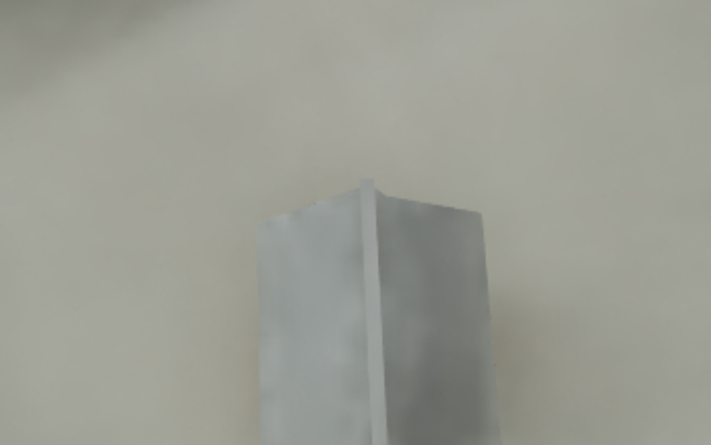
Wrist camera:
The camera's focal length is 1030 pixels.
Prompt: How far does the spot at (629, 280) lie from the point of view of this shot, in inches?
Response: The spot at (629, 280) sits about 10.0 inches away.

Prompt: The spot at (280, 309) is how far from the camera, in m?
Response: I'd say 0.171 metres.

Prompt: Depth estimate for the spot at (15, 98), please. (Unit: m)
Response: The depth is 0.268 metres.

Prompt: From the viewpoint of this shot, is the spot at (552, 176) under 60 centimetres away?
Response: Yep.

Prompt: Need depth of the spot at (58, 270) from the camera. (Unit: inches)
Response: The camera is 10.2 inches from the spot at (58, 270).

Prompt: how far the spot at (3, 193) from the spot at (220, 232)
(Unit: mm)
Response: Straight line: 56 millimetres.

